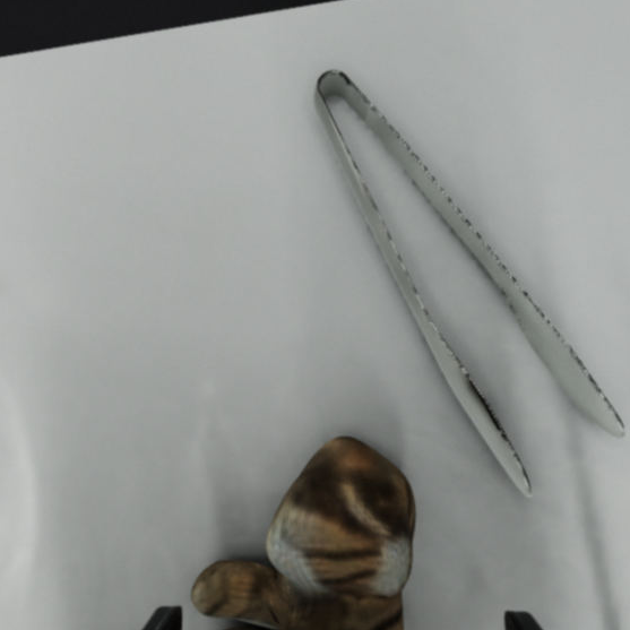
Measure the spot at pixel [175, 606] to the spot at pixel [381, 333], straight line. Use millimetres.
151 mm

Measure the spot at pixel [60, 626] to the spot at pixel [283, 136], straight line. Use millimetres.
276 mm

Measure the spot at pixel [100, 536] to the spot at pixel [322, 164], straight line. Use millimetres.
225 mm

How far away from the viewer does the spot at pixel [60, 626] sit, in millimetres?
236 mm

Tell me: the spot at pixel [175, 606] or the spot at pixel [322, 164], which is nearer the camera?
The spot at pixel [175, 606]

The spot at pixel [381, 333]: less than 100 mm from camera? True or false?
False

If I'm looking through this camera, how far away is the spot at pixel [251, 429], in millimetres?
236 mm

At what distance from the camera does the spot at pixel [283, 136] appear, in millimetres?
242 mm

